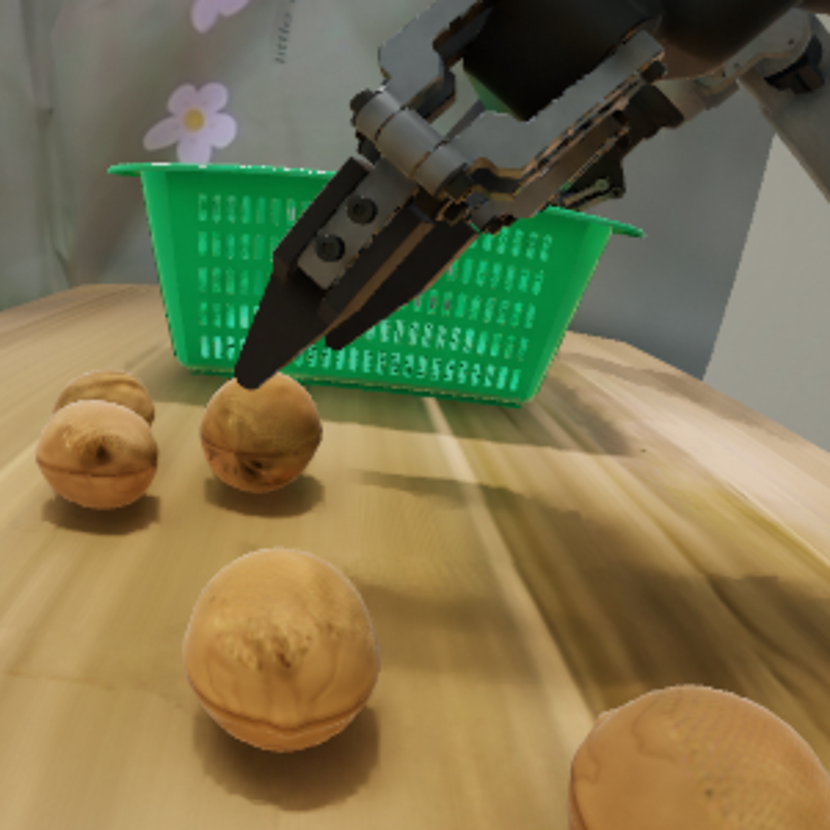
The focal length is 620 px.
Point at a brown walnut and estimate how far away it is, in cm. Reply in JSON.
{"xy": [266, 665], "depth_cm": 8.2}
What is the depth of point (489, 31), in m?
0.097
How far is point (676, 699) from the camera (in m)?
0.073
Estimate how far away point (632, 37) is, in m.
0.085
